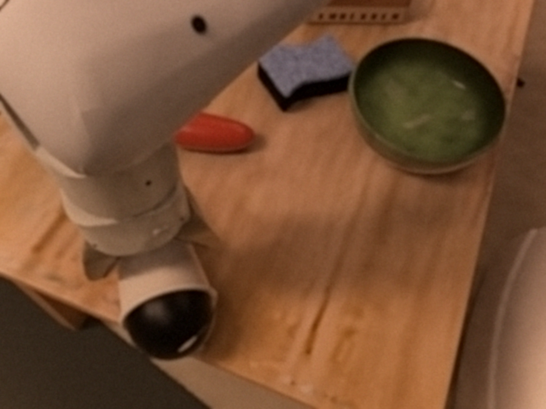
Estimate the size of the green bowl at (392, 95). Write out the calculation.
Actual size ≈ 18.8 cm
Edge pixels: (348, 86), (504, 125)
Apparent size = √((504 − 348)² + (125 − 86)²) = 161 px
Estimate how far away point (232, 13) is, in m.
0.242
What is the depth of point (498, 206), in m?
1.163
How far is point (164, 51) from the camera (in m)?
0.219
